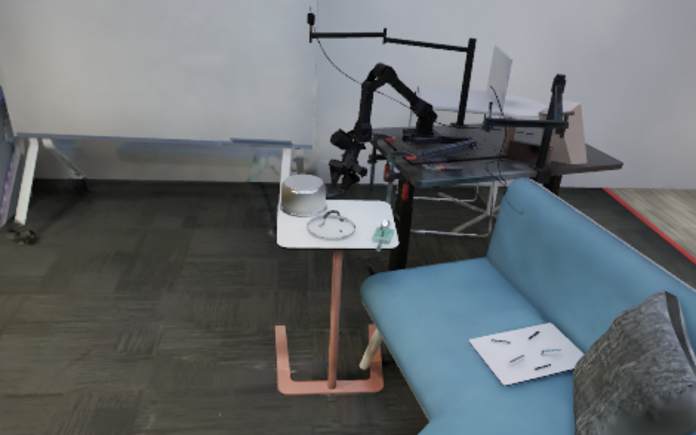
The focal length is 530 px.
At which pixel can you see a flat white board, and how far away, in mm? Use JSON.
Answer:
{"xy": [541, 342], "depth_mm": 1586}

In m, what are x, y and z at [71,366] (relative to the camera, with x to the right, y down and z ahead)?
(-1.036, 0.561, 2.064)

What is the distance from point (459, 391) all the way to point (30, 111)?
8.505ft

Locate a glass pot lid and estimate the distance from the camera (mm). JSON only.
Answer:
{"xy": [328, 231], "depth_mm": 1776}

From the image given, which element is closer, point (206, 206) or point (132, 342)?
point (132, 342)

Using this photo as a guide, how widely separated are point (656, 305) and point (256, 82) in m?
2.201

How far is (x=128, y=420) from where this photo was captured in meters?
1.847

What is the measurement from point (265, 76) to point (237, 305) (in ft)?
3.935

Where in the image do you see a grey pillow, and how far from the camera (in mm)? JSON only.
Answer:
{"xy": [653, 373], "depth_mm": 1116}

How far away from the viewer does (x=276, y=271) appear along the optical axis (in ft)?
8.873

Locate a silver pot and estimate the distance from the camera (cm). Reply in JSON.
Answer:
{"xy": [299, 191], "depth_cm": 187.6}

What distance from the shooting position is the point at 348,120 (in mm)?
3522

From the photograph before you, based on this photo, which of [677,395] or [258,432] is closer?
[677,395]

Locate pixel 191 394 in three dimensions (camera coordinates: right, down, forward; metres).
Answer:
(-0.565, 0.643, 1.963)

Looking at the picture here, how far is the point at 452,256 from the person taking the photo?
9.593ft

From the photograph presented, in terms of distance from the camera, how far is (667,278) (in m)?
1.355

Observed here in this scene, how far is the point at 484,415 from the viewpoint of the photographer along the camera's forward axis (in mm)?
1345

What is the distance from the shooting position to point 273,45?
9.060 ft

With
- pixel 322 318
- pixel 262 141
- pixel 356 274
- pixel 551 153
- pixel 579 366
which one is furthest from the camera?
pixel 262 141

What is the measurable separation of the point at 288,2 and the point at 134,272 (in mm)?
1516

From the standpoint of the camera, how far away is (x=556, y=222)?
1.694 metres
